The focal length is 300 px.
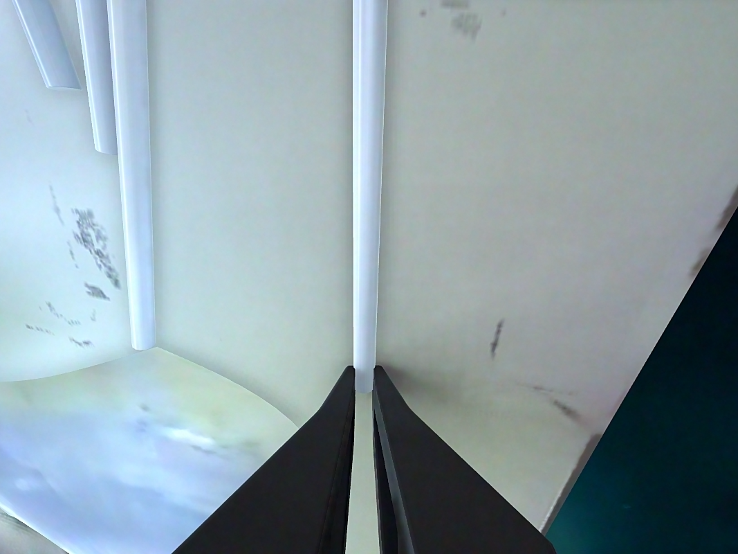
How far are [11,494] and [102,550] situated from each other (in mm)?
65

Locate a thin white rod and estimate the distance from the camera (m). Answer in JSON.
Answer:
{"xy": [131, 90], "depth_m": 0.085}

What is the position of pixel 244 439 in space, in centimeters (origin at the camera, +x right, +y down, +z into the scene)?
(-5.3, 7.0, 13.1)

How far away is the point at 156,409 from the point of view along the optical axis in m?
0.134

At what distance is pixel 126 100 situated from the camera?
8.5 cm

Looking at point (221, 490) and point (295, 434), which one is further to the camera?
point (221, 490)

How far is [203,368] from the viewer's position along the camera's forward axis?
0.125 meters

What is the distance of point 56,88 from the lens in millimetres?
90

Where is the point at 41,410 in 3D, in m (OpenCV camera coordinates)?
(-0.154, 0.063, 0.149)

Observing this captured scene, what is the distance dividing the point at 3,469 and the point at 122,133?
221mm

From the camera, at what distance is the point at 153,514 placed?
0.161 metres

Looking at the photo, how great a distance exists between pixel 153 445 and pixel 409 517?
0.485 ft

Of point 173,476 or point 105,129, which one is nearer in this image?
point 105,129

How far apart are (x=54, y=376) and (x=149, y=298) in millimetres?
72

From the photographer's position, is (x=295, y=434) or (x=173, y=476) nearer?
(x=295, y=434)

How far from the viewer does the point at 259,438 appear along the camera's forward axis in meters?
0.130

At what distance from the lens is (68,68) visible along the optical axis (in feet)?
0.290

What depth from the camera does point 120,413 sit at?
0.138 meters
